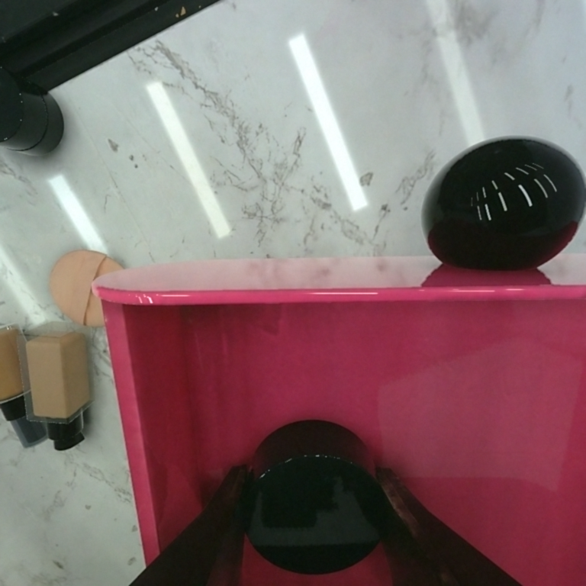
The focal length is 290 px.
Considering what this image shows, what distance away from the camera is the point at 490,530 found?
0.11 metres

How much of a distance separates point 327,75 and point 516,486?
0.795 ft

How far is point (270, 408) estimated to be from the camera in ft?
0.33

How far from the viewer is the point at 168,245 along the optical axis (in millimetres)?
223

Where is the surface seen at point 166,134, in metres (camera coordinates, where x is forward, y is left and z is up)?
(0.206, 0.089, 0.111)

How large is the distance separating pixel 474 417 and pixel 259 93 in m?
0.22

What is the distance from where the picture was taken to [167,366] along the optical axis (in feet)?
0.26

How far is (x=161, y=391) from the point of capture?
7.6 cm

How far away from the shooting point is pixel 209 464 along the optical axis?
0.10 meters

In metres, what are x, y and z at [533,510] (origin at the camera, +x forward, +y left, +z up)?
(0.110, -0.090, -0.082)

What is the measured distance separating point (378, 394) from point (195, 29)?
24.5 centimetres

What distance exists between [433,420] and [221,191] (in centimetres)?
19.2

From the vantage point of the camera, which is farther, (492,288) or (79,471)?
(79,471)

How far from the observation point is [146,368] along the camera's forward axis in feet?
0.23

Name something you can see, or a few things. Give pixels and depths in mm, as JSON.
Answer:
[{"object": "beige foundation bottle", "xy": [46, 349], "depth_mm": 207}]

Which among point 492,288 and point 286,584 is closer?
point 492,288

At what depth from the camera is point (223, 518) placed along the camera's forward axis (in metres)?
0.07

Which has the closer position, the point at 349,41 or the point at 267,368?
the point at 267,368
